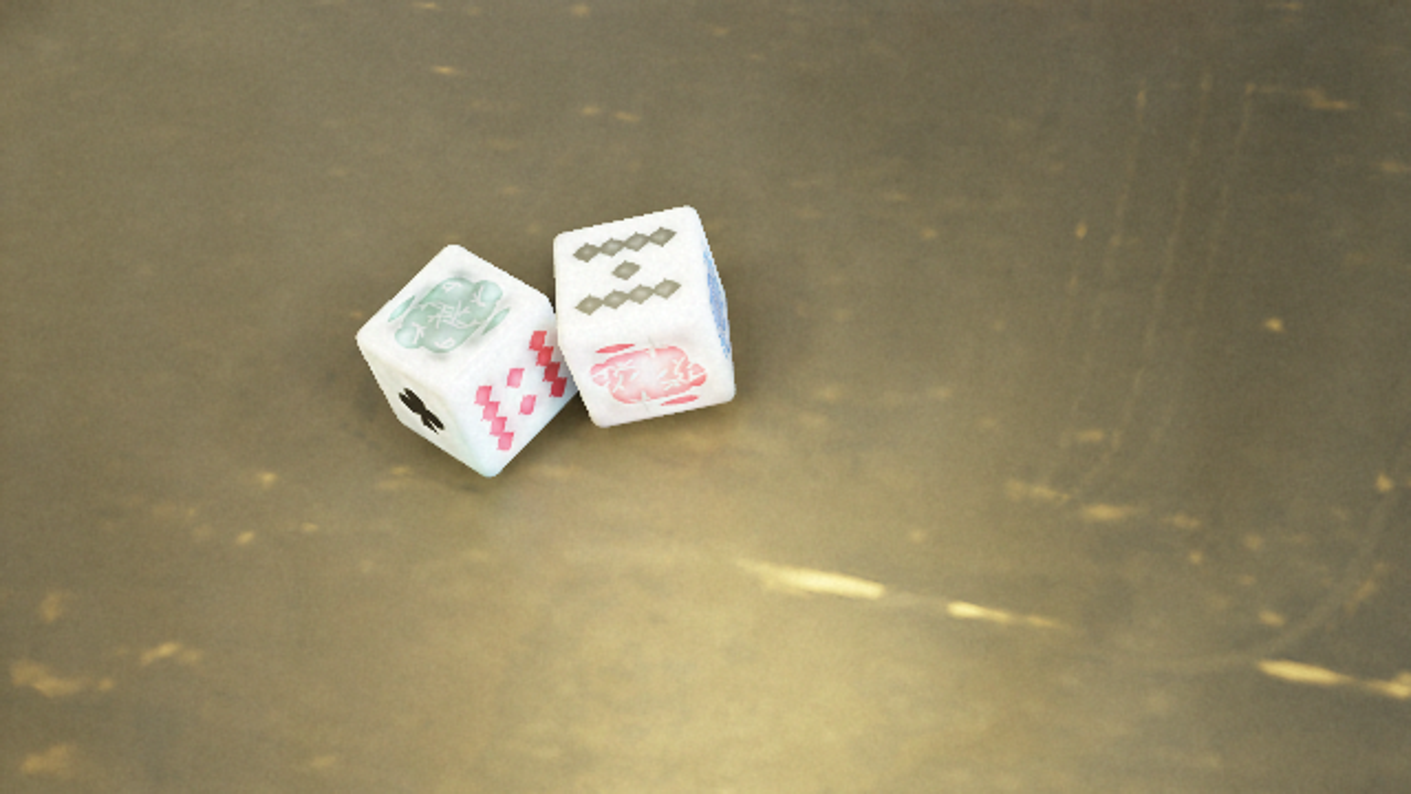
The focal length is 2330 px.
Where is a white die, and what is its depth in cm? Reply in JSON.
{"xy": [468, 345], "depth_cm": 24.5}
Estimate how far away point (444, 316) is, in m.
0.248
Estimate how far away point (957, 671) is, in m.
0.227
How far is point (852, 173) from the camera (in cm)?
27.1
